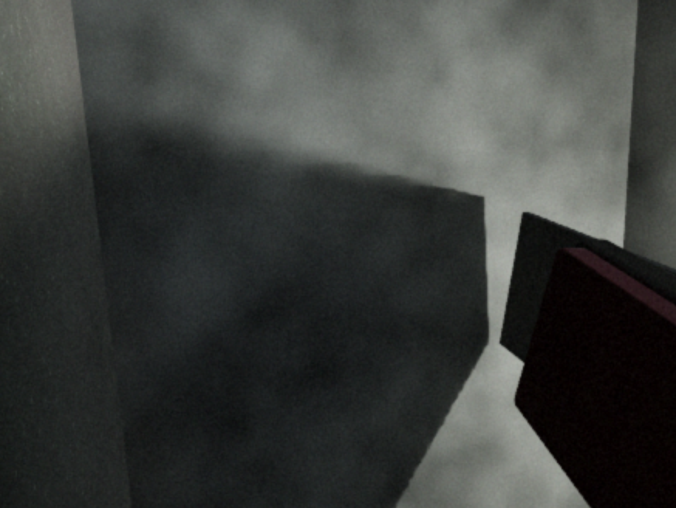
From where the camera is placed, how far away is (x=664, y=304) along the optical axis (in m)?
0.061

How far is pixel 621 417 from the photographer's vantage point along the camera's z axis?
2.45 inches

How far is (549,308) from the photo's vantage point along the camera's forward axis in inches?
3.03

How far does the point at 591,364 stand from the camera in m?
0.068

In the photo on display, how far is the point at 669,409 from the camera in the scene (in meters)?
0.056

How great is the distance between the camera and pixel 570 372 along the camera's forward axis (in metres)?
0.072

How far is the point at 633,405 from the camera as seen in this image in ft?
0.199

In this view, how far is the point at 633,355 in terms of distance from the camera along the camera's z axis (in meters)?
0.061
